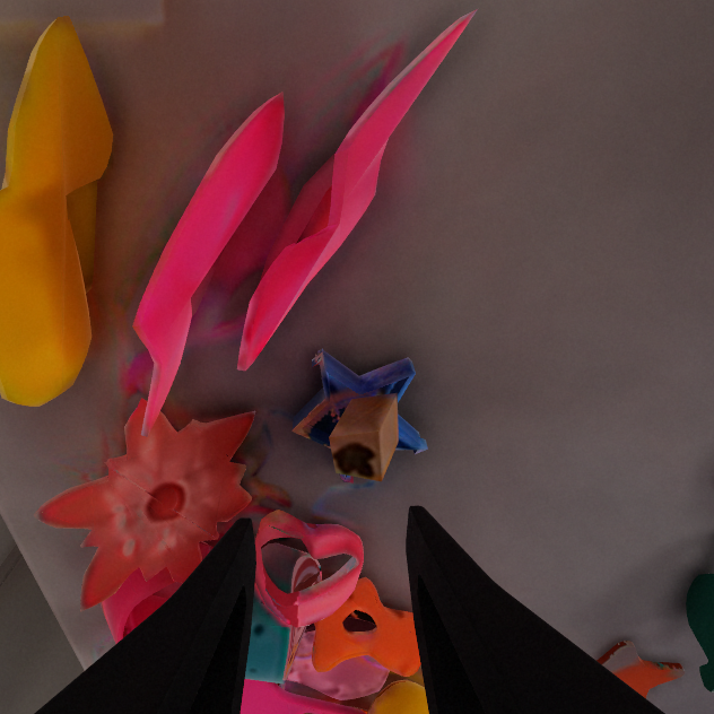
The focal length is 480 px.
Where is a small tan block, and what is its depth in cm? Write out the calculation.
Pixel: (367, 429)
Edges: (363, 397), (363, 477)
Apparent span = 477 − 397 = 80 px
Actual span ≈ 2.5 cm
Depth = focal length × actual span / apparent span = 480 × 2.5 / 80 = 15.0 cm
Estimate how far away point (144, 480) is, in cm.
15.4
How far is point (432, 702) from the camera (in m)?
0.091
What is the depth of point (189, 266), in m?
0.106
